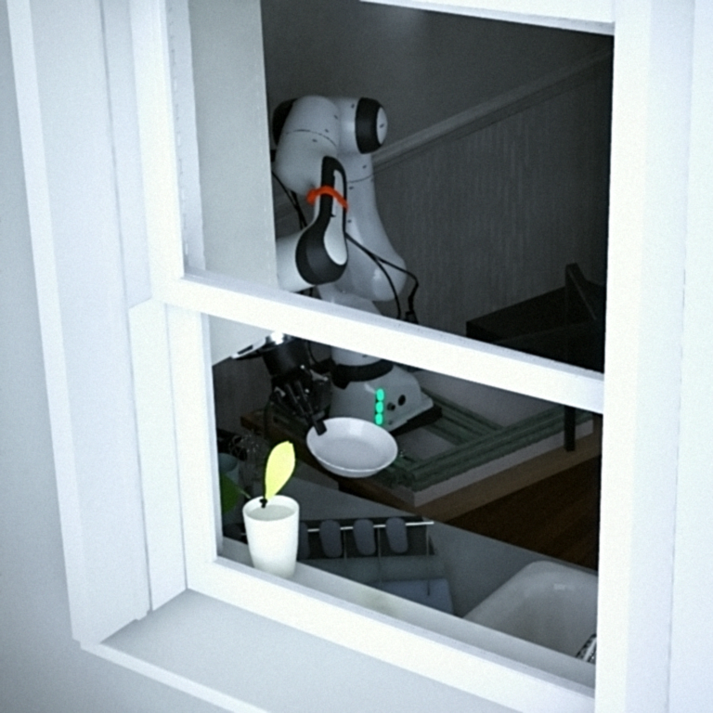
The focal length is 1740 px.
What's nearer the camera in this picture, the surface at <106, 512> or the white dish located at <369, 451>? Reply in plain English.
The surface at <106, 512> sits closer.
What depth does the camera see the surface at <374, 271> at? Reply in plain English.
Around 337 centimetres.
How far do you reckon the surface at <374, 271> is from the white dish located at <369, 451>? Reply in plain English.
Close to 51 centimetres.
Is the surface at <350, 557> or the surface at <136, 553> the nearer one? Reply in plain English.
It's the surface at <136, 553>.
